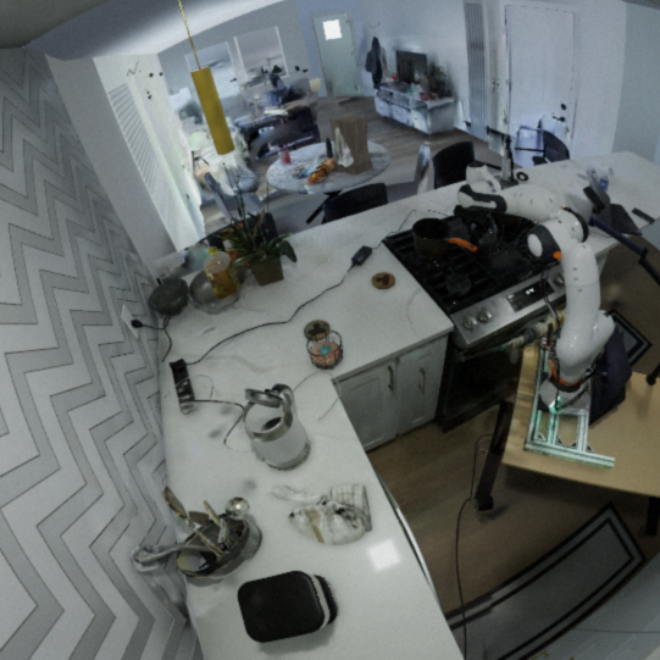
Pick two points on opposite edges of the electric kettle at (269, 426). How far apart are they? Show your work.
Physical span ≈ 14.2 cm
Endpoints: (247, 435), (297, 417)
Span in pixels = sqrt((297 - 247)^2 + (435 - 417)^2) = 53 px
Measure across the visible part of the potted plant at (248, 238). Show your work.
Physical span ≈ 29.8 cm
Endpoints: (228, 222), (281, 265)
Span in pixels = sqrt((281 - 228)^2 + (265 - 222)^2) = 68 px
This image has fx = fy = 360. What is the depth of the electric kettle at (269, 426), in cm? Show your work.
Depth = focal length * physical span / span in pixels = 360 * 14.2 / 53 = 96.5 cm
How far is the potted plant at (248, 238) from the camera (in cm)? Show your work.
Depth = focal length * physical span / span in pixels = 360 * 29.8 / 68 = 157.8 cm
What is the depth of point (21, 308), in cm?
62.9
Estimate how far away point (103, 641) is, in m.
0.390
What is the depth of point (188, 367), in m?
1.382
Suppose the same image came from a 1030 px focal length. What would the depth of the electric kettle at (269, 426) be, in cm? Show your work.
Depth = focal length * physical span / span in pixels = 1030 * 14.2 / 53 = 276.0 cm
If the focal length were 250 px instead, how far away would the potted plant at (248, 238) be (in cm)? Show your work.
Depth = focal length * physical span / span in pixels = 250 * 29.8 / 68 = 109.6 cm
